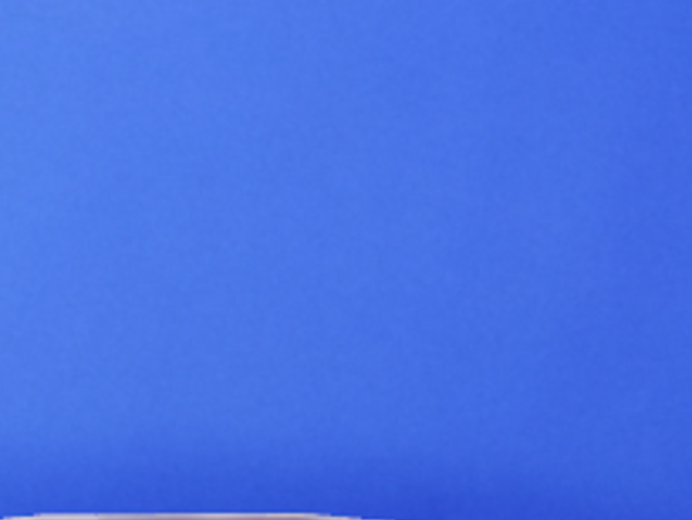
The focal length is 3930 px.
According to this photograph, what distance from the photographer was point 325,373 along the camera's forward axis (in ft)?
1.37

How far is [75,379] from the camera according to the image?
0.42 m

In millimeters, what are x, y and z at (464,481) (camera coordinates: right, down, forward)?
(13, 24, 428)

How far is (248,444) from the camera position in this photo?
1.394ft

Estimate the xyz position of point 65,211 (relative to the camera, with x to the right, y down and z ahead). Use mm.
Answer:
(-28, -5, 400)

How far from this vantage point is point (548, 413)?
419 mm

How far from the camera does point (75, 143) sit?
394 mm

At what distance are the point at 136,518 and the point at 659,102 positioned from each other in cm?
6.6

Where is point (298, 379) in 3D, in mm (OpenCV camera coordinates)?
(-5, 13, 418)

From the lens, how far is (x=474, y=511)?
1.415ft

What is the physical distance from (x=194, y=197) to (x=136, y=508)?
4.7 cm

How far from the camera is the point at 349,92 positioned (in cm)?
39.0

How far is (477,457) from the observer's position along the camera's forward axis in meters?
0.42

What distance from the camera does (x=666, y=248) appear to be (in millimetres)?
400

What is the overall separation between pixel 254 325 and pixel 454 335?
21 millimetres
